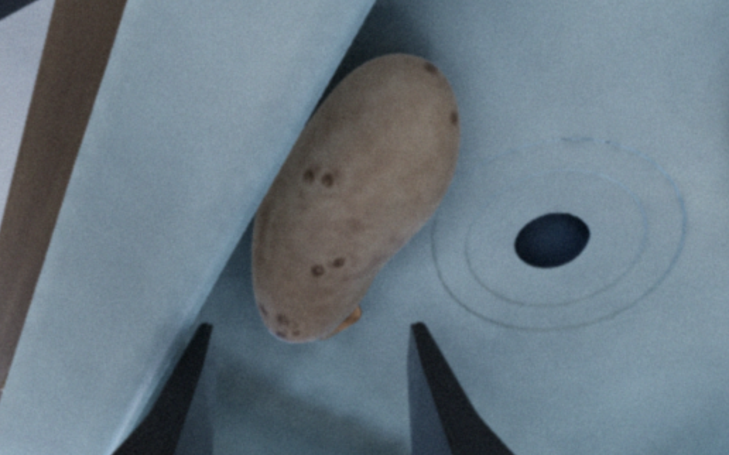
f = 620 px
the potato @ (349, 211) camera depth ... 119 mm
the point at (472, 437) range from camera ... 102 mm
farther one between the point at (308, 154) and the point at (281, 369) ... the point at (281, 369)
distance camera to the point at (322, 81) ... 86 mm
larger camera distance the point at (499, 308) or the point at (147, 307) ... the point at (499, 308)
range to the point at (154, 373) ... 120 mm
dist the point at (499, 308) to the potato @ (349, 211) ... 75 mm
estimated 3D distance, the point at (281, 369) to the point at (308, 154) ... 93 mm
